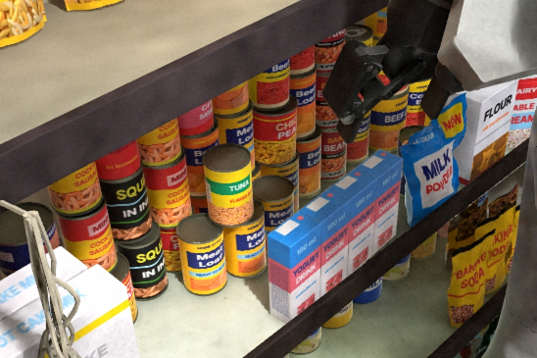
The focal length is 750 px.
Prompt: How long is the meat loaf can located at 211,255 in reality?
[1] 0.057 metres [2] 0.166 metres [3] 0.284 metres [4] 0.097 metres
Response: [4]

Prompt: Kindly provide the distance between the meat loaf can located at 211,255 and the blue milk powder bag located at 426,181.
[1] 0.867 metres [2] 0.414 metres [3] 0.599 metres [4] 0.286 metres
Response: [4]

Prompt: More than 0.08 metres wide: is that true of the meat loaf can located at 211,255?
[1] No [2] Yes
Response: [1]

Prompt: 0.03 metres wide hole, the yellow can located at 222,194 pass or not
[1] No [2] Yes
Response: [1]

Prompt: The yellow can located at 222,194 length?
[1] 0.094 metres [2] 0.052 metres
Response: [1]

